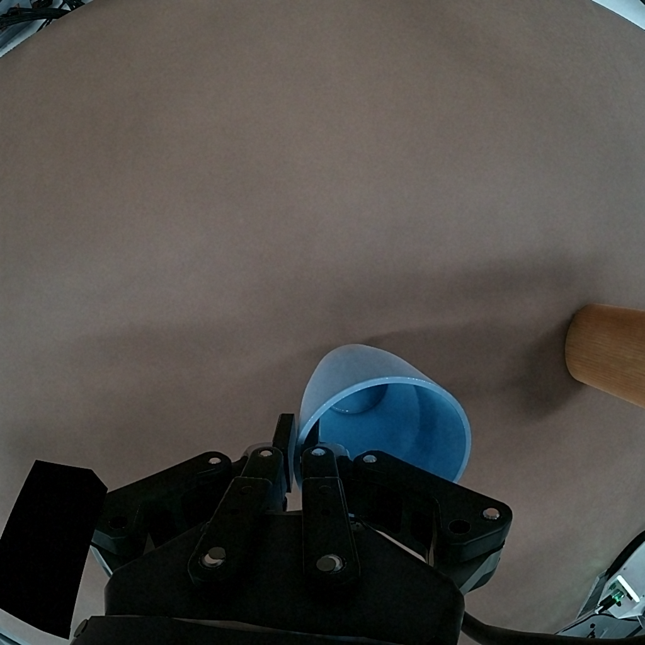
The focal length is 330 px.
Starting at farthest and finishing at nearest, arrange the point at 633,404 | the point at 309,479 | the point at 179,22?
the point at 633,404, the point at 179,22, the point at 309,479

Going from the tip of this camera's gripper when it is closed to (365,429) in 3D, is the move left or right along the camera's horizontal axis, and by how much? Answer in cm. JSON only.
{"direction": "right", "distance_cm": 3.9}

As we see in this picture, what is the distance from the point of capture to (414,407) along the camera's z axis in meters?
0.193

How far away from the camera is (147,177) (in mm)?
234

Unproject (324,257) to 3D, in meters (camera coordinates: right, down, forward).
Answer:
(0.001, -0.049, 0.250)

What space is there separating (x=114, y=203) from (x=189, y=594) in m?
0.285

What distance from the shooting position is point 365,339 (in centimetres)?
26.0

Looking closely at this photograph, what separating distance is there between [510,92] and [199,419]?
422mm

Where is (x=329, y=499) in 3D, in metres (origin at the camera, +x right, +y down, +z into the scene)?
(0.002, 0.047, 0.081)

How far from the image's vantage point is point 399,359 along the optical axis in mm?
161

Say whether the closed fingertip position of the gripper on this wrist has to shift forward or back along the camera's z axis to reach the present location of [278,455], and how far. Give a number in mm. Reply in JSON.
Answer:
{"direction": "back", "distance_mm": 47}

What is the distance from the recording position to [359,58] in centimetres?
22.8

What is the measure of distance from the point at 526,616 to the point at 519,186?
671mm

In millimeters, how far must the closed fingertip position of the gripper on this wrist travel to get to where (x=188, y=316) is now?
147

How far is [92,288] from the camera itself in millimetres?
243

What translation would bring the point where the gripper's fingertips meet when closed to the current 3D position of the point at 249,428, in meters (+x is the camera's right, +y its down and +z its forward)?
(-0.052, 0.033, 0.106)

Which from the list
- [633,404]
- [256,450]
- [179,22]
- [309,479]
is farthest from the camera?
[633,404]

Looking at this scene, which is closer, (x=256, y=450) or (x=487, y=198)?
(x=256, y=450)

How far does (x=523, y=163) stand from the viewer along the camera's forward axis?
24.6 cm

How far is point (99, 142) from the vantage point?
22.5cm

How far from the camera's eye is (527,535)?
0.304 metres

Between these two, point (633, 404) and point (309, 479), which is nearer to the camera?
point (309, 479)

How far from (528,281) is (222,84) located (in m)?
0.319

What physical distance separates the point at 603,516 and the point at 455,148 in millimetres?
542

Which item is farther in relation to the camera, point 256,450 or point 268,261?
point 268,261

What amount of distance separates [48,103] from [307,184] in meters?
0.306

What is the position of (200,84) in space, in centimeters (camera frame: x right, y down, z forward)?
(-10.5, -20.6, 22.5)
